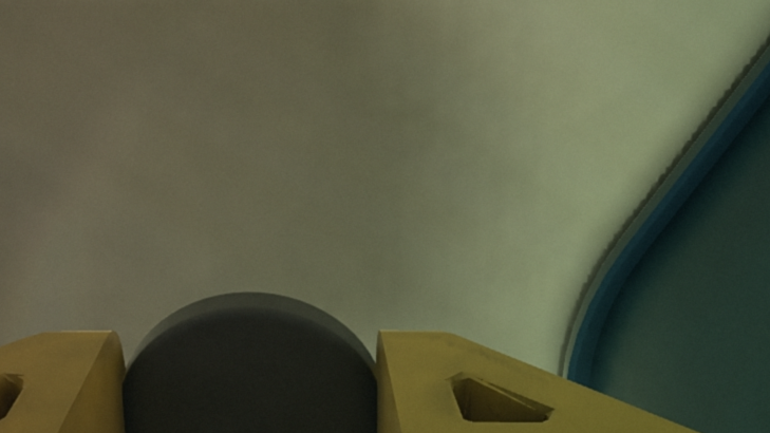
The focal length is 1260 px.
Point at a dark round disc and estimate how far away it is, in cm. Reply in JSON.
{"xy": [275, 382], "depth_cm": 8.7}
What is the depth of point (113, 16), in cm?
17.8
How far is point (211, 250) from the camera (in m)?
0.20
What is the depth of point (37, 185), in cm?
19.1
